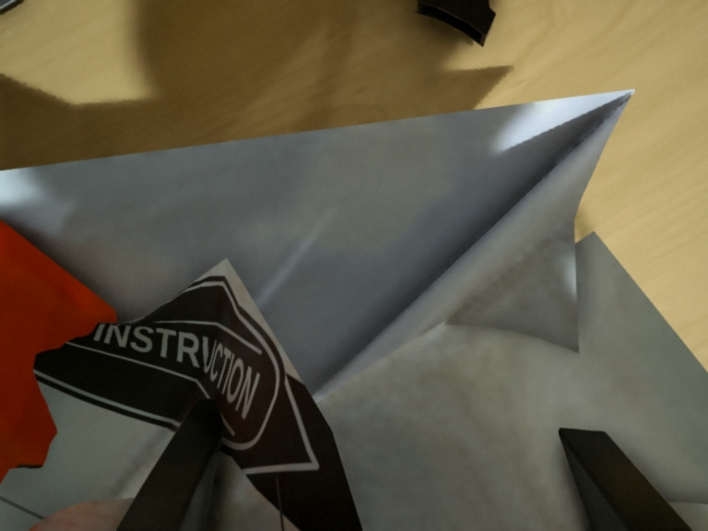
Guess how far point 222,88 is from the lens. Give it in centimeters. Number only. 24.7
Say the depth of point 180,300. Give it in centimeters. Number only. 11.0
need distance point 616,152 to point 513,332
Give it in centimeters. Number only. 18.1
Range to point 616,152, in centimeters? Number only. 24.7
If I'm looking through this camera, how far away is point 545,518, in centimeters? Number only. 7.4
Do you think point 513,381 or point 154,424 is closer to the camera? point 513,381
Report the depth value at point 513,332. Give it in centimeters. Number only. 10.2
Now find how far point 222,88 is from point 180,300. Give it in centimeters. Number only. 16.4
